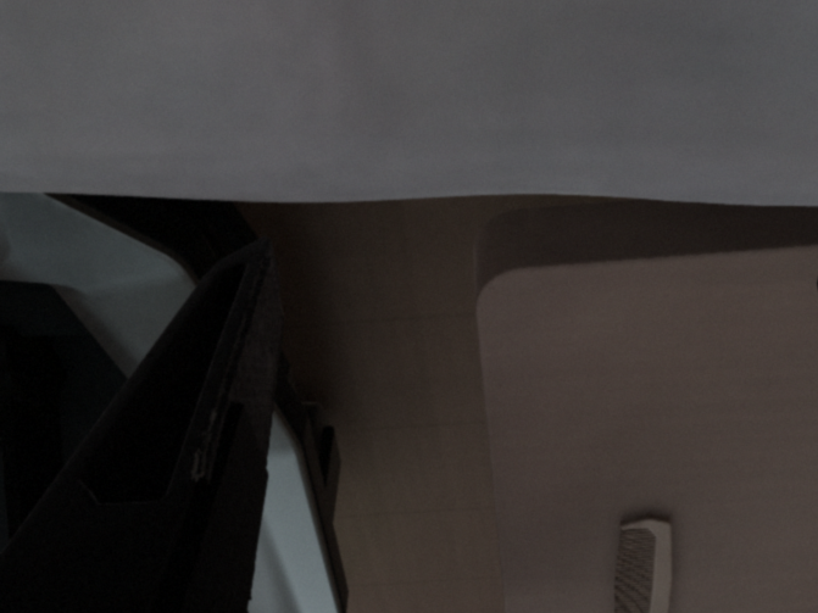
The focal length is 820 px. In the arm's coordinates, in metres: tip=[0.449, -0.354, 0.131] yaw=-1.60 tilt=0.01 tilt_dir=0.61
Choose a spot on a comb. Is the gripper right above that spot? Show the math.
Comb: pixel (649, 567)
Where the gripper would land: (521, 58)
Gap right in the image ≈ 0.059 m
Gap up in the image ≈ -0.279 m
Image right, in the arm's axes = (cos(yaw), sin(yaw)) = (cos(-1.60), sin(-1.60)) = (-0.029, -1.000)
Image up, in the arm's axes = (-sin(yaw), cos(yaw)) = (1.000, -0.029)
Move = gap right × image right + gap up × image up = 0.059 × (-0.029, -1.000) + (-0.279) × (1.000, -0.029) = (-0.281, -0.051) m
Target = tip + move = (0.449, -0.354) + (-0.281, -0.051) = (0.168, -0.405) m
Distance to move = √((-0.281)² + (-0.051)²) = 0.286 m
Lined up (within 0.02 m)? 0.286 ≥ 0.02, so no
